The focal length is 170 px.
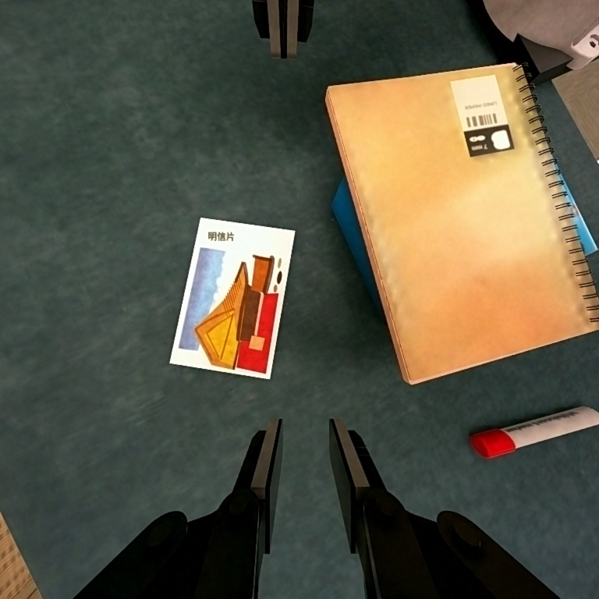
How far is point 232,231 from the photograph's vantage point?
0.172 metres

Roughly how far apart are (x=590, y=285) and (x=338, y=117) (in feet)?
0.706

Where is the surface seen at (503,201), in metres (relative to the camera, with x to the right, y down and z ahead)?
(0.148, -0.071, 0.126)

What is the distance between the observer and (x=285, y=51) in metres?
0.090

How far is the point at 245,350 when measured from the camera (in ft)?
0.546

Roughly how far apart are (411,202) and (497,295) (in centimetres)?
8.9

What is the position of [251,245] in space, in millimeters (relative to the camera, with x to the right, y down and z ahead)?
(-48, -54, 172)

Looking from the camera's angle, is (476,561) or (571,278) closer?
(476,561)

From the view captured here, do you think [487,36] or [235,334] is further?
[487,36]

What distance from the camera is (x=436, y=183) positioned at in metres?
0.123

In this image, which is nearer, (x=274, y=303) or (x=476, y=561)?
(x=476, y=561)

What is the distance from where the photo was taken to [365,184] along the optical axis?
0.120 m

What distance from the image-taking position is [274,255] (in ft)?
0.568

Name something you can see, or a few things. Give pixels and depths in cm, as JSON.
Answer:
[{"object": "tan spiral notebook", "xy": [497, 205], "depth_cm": 12.5}, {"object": "white picture card", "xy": [221, 334], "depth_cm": 16.6}]

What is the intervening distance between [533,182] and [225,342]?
0.909 ft

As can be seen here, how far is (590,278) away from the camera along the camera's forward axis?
127 mm

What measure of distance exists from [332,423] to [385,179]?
0.514 feet

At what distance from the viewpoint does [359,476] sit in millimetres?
62
